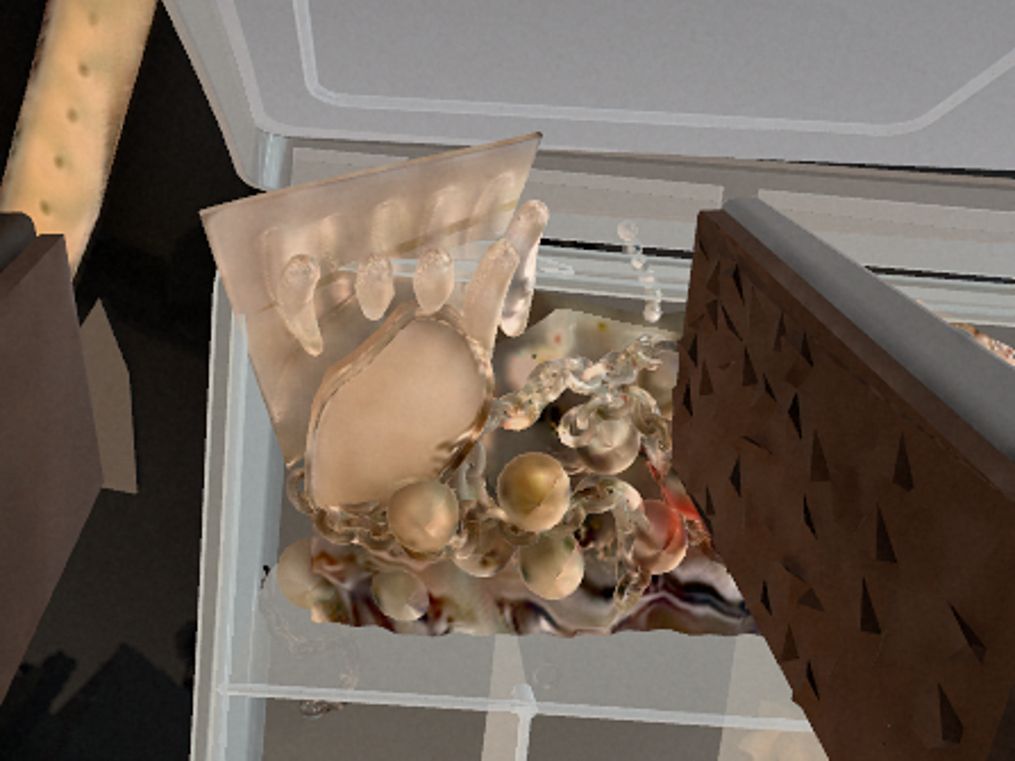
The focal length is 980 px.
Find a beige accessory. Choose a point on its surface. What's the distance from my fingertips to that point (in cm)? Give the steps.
Where the fingertips would meet: at (386, 349), depth ~ 8.8 cm
Beige accessory: at (328, 335), depth ~ 12.9 cm
Forward = object depth - fingertip depth = 12.9 - 8.8 = 4.1 cm
Right of the fingertips ~ -1.0 cm
Down from the fingertips ~ -0.1 cm
Total distance = sqrt(forward**2 + right**2 + down**2) = sqrt(4.1**2 + (-1.0)**2 + (-0.1)**2) = 4.2 cm
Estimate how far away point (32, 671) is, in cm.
17.4
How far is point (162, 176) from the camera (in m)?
0.161
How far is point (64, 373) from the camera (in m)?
0.080
